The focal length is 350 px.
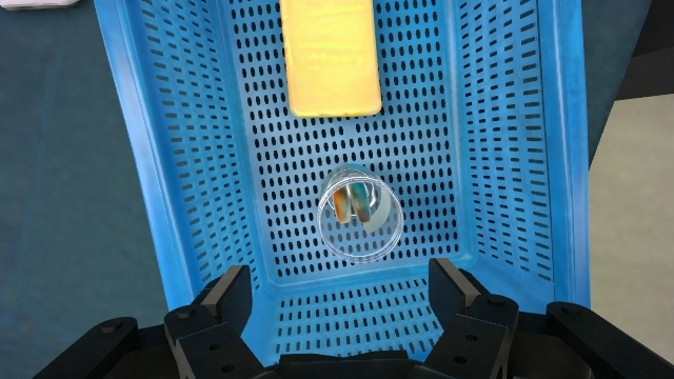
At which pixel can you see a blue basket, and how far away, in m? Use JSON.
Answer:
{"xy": [565, 110], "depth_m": 0.203}

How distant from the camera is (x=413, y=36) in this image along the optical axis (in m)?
0.288

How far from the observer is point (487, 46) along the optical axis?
25.4 centimetres

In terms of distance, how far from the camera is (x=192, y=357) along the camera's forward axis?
2.91 inches

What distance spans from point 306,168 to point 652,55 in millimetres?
454

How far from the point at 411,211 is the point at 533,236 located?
0.099 meters

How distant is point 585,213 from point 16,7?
443mm

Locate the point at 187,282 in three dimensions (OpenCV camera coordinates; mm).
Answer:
(-92, 58, 213)

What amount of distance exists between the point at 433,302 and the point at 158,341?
10.1 cm

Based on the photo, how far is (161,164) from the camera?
0.202 meters

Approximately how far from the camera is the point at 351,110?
26.8 cm

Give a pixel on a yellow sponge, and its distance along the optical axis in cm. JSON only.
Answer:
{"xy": [344, 76], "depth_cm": 26.5}

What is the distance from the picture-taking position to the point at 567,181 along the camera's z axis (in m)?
0.210

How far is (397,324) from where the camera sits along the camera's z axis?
0.868ft

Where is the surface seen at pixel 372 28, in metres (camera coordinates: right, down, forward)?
(0.026, -0.121, 0.260)

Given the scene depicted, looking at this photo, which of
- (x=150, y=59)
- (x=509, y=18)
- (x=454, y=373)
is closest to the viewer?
(x=454, y=373)

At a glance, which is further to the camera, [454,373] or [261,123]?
[261,123]

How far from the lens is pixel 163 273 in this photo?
212 mm

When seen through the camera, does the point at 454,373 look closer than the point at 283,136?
Yes
